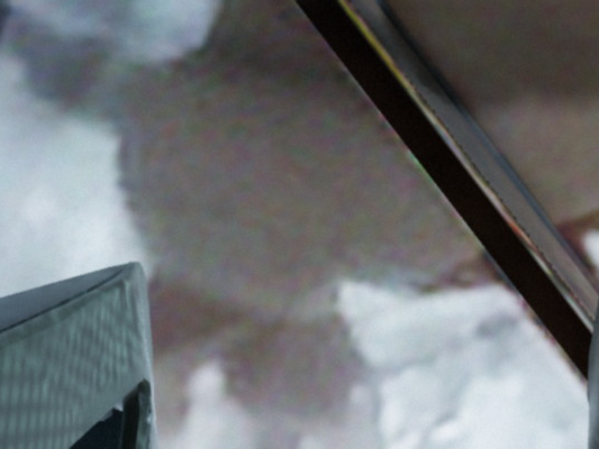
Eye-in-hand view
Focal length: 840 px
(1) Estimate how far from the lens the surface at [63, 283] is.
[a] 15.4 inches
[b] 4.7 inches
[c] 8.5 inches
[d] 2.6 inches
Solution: d
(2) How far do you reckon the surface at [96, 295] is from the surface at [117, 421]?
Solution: 0.7 inches
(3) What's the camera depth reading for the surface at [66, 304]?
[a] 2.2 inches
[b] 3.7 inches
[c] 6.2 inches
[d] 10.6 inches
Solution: a
